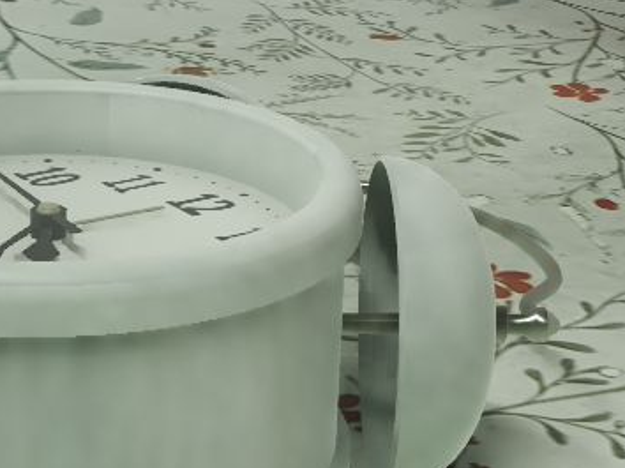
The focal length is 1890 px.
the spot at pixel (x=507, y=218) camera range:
45.8 cm
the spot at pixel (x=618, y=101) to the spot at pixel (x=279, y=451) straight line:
29.3 cm
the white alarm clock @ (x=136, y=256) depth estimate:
26.7 cm
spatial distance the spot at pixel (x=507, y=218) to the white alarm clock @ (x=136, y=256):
20.4 cm
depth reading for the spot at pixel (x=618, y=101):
56.0 cm
